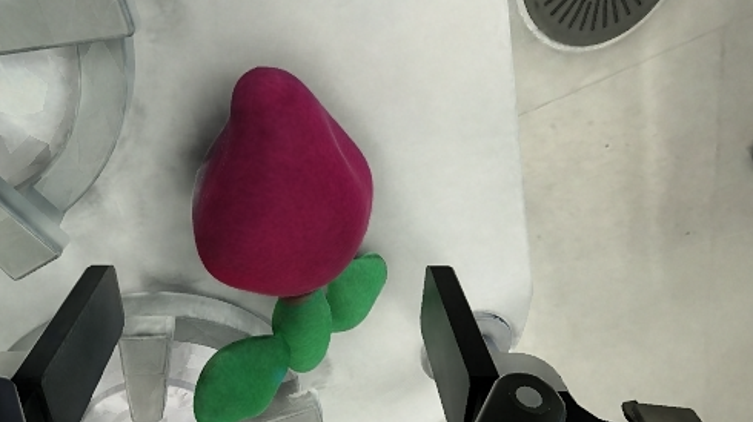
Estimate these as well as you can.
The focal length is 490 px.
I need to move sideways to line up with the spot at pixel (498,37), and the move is 7.3 cm right.
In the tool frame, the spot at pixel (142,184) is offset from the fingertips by 4.7 cm left, 1.0 cm up and 3.2 cm forward.
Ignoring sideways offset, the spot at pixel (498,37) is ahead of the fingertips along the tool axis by 5.1 cm.
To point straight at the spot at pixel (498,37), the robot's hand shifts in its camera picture up.
